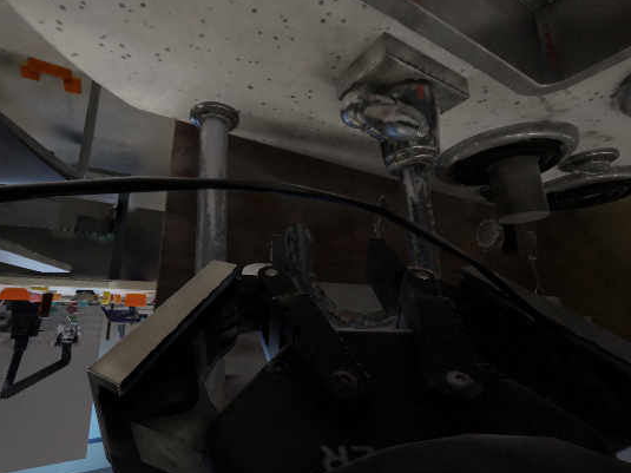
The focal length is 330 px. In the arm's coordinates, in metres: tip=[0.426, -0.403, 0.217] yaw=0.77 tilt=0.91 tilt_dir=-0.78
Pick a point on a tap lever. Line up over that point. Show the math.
Tap lever: pixel (379, 115)
Where the gripper would land: (313, 22)
Error right in the image ~ 0.036 m
Error up in the image ~ -0.002 m
Image right, in the arm's axes = (cos(yaw), sin(yaw)) = (cos(0.77), sin(0.77)) = (0.718, 0.696)
Image up, in the arm's axes = (-sin(yaw), cos(yaw)) = (-0.696, 0.718)
Move = error right * image right + error up * image up = 0.036 * (0.718, 0.696) + (-0.002) * (-0.696, 0.718) = (0.027, 0.024) m
Goal = tip + move = (0.426, -0.403) + (0.027, 0.024) = (0.453, -0.379) m
Distance to move = sqrt(0.027**2 + 0.024**2) = 0.036 m
Lined up already (within 0.02 m)? 0.036 >= 0.02, so no
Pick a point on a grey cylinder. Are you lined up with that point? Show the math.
Grey cylinder: pixel (521, 198)
Where the gripper would land: (313, 22)
Error right in the image ~ 0.221 m
Error up in the image ~ -0.138 m
Image right, in the arm's axes = (cos(yaw), sin(yaw)) = (cos(0.77), sin(0.77)) = (0.718, 0.696)
Image up, in the arm's axes = (-sin(yaw), cos(yaw)) = (-0.696, 0.718)
Move = error right * image right + error up * image up = 0.221 * (0.718, 0.696) + (-0.138) * (-0.696, 0.718) = (0.255, 0.055) m
Goal = tip + move = (0.426, -0.403) + (0.255, 0.055) = (0.681, -0.348) m
Distance to move = sqrt(0.255**2 + 0.055**2) = 0.261 m
Lined up (within 0.02 m)? 0.261 >= 0.02, so no
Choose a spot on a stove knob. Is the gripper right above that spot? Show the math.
Stove knob: pixel (591, 164)
Where the gripper would land: (313, 22)
Error right in the image ~ 0.338 m
Error up in the image ~ -0.172 m
Image right, in the arm's axes = (cos(yaw), sin(yaw)) = (cos(0.77), sin(0.77)) = (0.718, 0.696)
Image up, in the arm's axes = (-sin(yaw), cos(yaw)) = (-0.696, 0.718)
Move = error right * image right + error up * image up = 0.338 * (0.718, 0.696) + (-0.172) * (-0.696, 0.718) = (0.362, 0.112) m
Goal = tip + move = (0.426, -0.403) + (0.362, 0.112) = (0.788, -0.291) m
Distance to move = sqrt(0.362**2 + 0.112**2) = 0.379 m
Lined up (within 0.02 m)? 0.379 >= 0.02, so no
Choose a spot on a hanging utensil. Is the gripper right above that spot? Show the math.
Hanging utensil: pixel (487, 228)
Where the gripper would land: (313, 22)
Error right in the image ~ 0.246 m
Error up in the image ~ -0.230 m
Image right, in the arm's axes = (cos(yaw), sin(yaw)) = (cos(0.77), sin(0.77)) = (0.718, 0.696)
Image up, in the arm's axes = (-sin(yaw), cos(yaw)) = (-0.696, 0.718)
Move = error right * image right + error up * image up = 0.246 * (0.718, 0.696) + (-0.230) * (-0.696, 0.718) = (0.337, 0.006) m
Goal = tip + move = (0.426, -0.403) + (0.337, 0.006) = (0.763, -0.397) m
Distance to move = sqrt(0.337**2 + 0.006**2) = 0.337 m
Lined up (within 0.02 m)? 0.337 >= 0.02, so no
